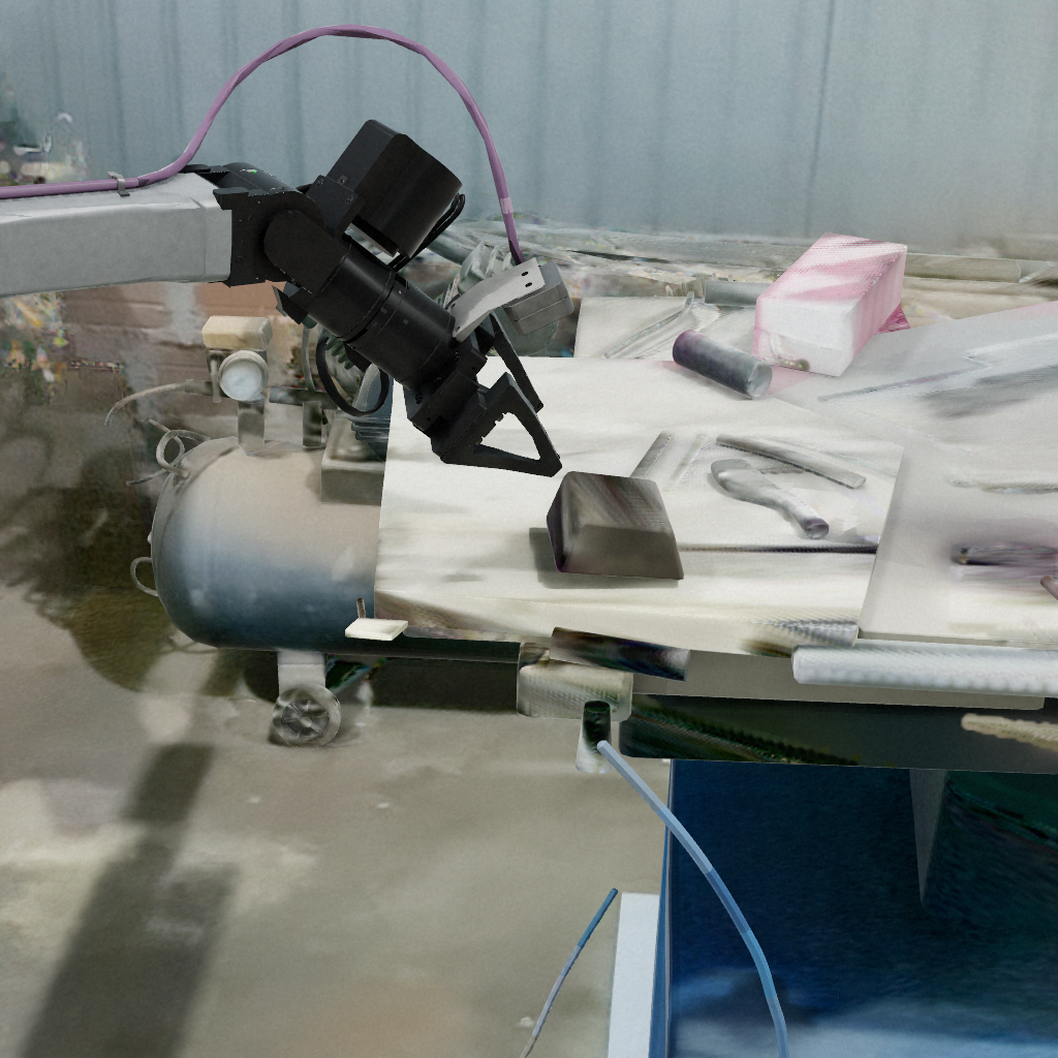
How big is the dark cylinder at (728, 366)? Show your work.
True size ~ 9.6 cm
Endpoints: (674, 341), (770, 385)
Apparent size = sqrt((770 - 674)**2 + (385 - 341)**2) = 106 px
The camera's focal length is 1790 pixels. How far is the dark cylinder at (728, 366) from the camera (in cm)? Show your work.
Distance = focal length * true size / apparent size = 1790 * 9.6 / 106 = 162.1 cm
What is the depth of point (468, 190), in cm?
272.1
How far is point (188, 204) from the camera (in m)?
1.037
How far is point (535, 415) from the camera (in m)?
1.151
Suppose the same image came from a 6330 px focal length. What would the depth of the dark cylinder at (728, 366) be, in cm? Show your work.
Distance = focal length * true size / apparent size = 6330 * 9.6 / 106 = 573.3 cm
